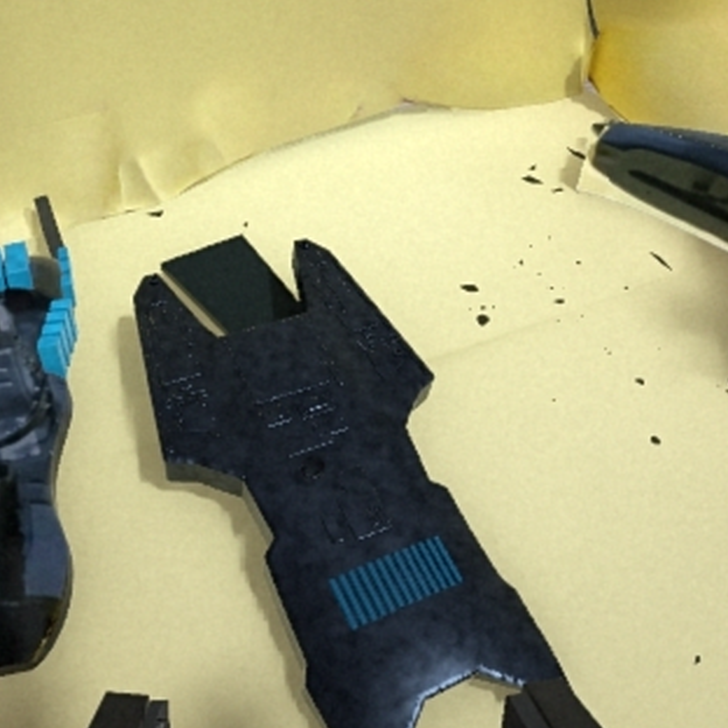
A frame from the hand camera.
How far does the yellow upright board at 701,1 lie from the point of view of this shot? Answer: about 0.561 m
What's the depth of pixel 260,341 in this frame? Answer: about 0.251 m
From the camera, how far is pixel 453,96? Answer: about 0.480 m
Which is further off, pixel 274,327 or pixel 267,530? Answer: pixel 274,327
Can you tell how far pixel 348,512 is from the camera? Answer: about 0.215 m
What's the depth to pixel 40,190? Answer: about 0.352 m
Checking: how far is pixel 407,351 from my camera right now? Answer: about 0.264 m
